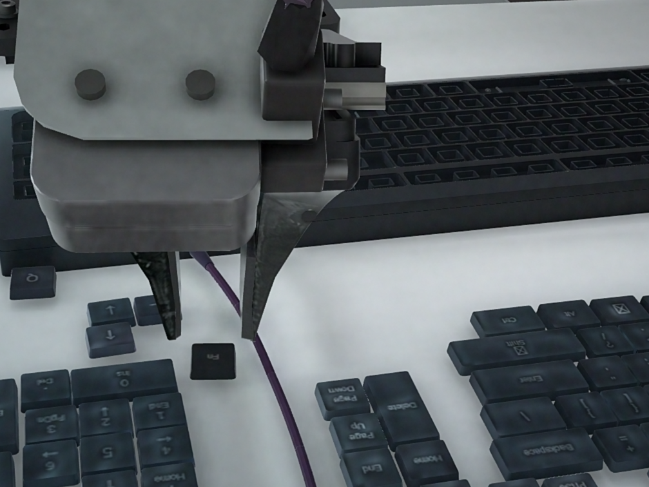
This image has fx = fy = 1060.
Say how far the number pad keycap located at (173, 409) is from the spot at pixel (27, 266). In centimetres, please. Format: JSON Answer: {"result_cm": 10.6}
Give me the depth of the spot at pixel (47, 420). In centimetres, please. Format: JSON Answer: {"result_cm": 33.3}
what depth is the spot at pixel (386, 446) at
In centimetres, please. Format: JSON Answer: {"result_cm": 33.2}
